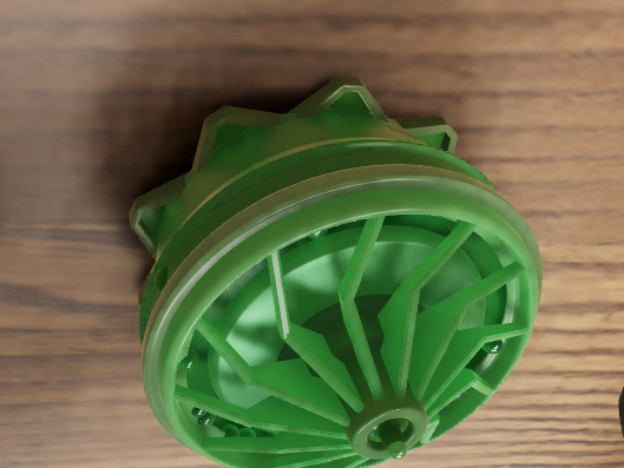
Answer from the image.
point (229, 393) z distance from camera: 104 millimetres.
point (605, 218) z distance from camera: 140 millimetres.
distance point (605, 218) to point (544, 24): 42 millimetres.
point (564, 14) camera distance: 111 millimetres.
d(point (104, 307), point (621, 198)): 83 millimetres.
point (564, 14) distance from point (229, 393): 65 millimetres.
point (544, 24) range from camera: 111 millimetres.
